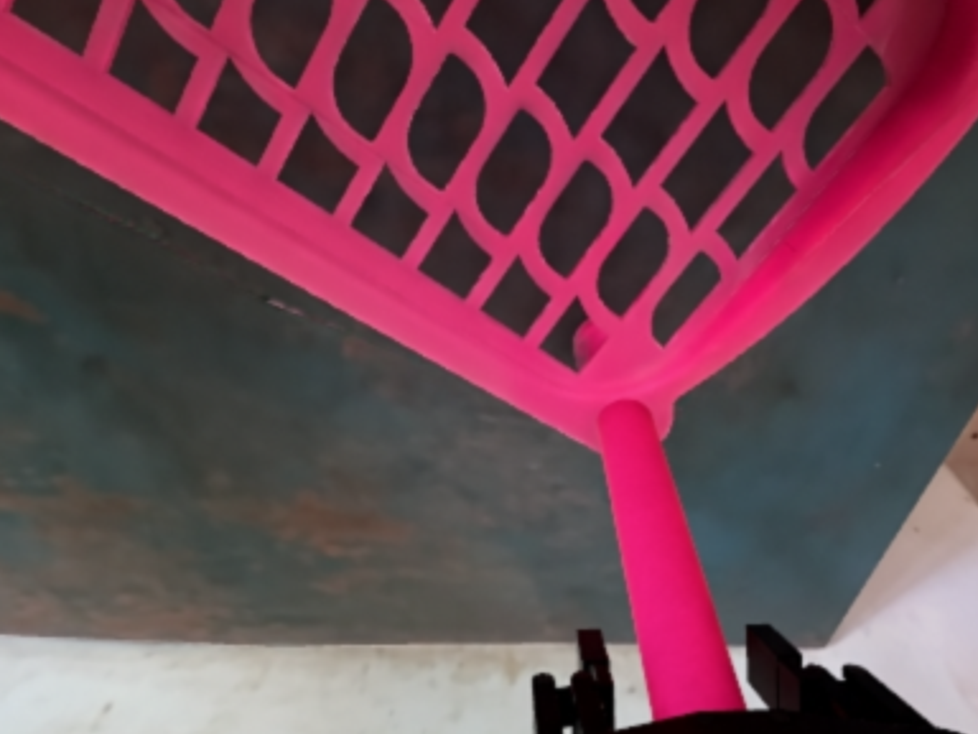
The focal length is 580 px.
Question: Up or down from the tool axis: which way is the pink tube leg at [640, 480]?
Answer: Up

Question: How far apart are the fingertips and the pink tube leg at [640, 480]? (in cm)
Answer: 6.5cm

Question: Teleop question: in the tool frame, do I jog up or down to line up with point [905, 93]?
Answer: Up

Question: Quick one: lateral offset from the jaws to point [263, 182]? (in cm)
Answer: Left: 14.0cm

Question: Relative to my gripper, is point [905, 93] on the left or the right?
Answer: Right

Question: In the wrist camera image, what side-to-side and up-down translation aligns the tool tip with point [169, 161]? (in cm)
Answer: Left: 17.2cm / up: 16.2cm

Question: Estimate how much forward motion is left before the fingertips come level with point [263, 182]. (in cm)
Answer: 3.7cm

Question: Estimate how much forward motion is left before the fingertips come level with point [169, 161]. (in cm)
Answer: 3.4cm

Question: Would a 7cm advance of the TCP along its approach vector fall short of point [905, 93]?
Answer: No

